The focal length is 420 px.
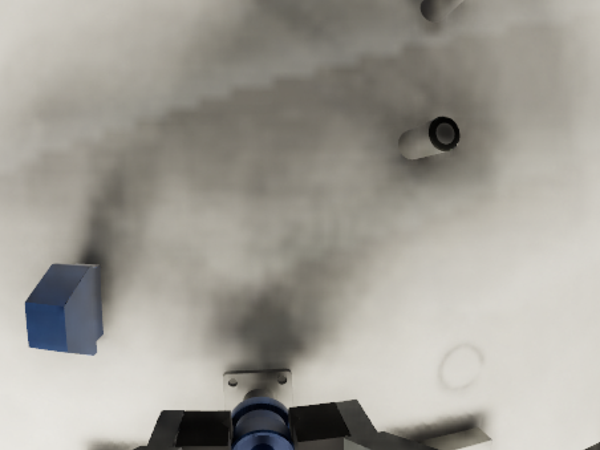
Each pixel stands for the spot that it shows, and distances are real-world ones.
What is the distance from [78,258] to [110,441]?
5.2 cm

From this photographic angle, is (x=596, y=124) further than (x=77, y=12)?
Yes

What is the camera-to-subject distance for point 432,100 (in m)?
0.105

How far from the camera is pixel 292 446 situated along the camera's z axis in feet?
0.256

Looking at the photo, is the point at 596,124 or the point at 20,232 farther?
the point at 596,124

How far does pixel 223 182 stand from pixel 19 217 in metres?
0.055

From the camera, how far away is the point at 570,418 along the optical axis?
0.119m

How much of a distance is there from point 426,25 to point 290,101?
0.148 ft

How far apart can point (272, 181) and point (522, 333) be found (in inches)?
3.41

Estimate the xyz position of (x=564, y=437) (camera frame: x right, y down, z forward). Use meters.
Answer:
(0.095, 0.078, 0.120)

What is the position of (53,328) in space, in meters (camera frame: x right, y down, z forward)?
(-0.047, 0.021, 0.071)

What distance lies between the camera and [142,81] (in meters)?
0.095

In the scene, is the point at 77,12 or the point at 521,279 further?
the point at 521,279

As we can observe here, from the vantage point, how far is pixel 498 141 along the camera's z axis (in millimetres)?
109

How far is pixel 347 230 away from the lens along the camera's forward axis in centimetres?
10.4

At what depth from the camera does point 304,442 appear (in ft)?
0.225

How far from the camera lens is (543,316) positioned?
0.374 feet
